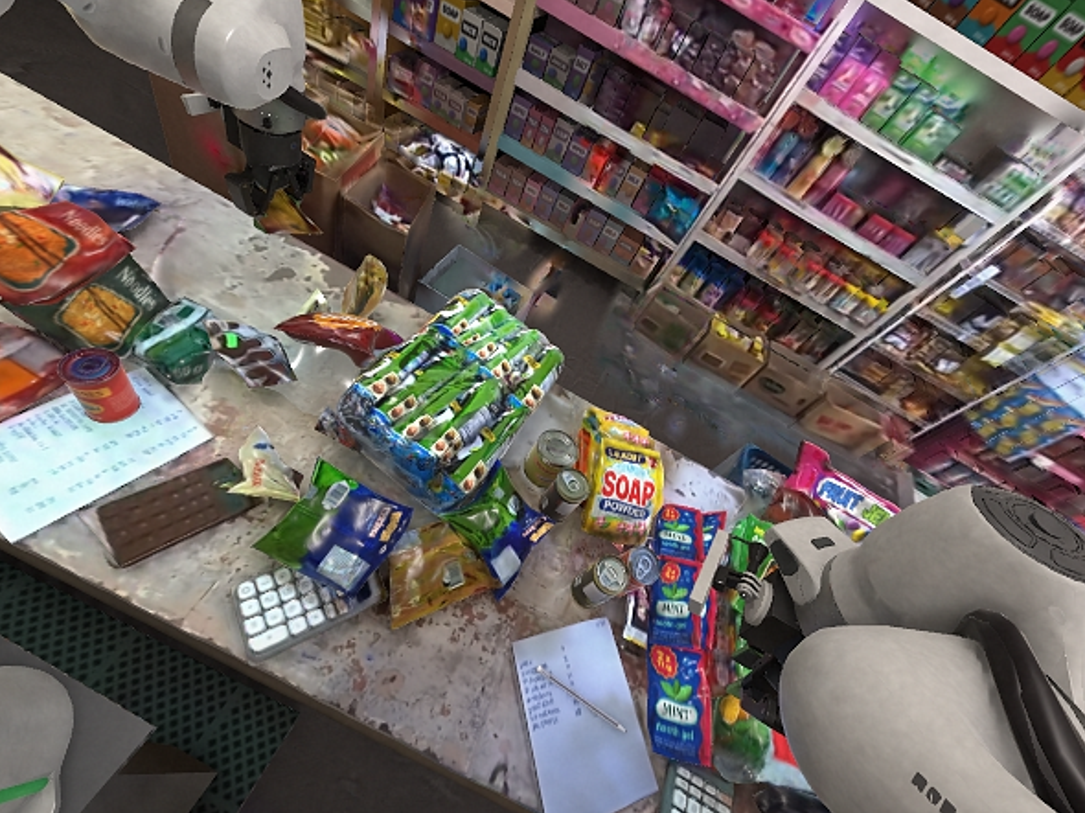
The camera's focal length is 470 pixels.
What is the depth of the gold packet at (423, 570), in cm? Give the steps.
Real span ~ 11.8 cm
Edges: (388, 585), (477, 550)
Span in the image = sqrt((477 - 388)**2 + (585 - 550)**2) = 96 px
Depth = focal length * real span / span in the image = 470 * 11.8 / 96 = 57.8 cm
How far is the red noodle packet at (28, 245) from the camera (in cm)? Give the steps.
Real span ~ 12.9 cm
Edges: (15, 210), (50, 303)
Span in the image = sqrt((50 - 15)**2 + (303 - 210)**2) = 99 px
Depth = focal length * real span / span in the image = 470 * 12.9 / 99 = 61.2 cm
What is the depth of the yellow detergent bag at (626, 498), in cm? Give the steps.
Real span ~ 15.6 cm
Edges: (618, 544), (636, 447)
Span in the image = sqrt((636 - 618)**2 + (544 - 447)**2) = 99 px
Depth = focal length * real span / span in the image = 470 * 15.6 / 99 = 74.1 cm
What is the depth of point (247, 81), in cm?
50.1
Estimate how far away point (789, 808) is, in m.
0.584
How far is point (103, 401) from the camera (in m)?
0.566
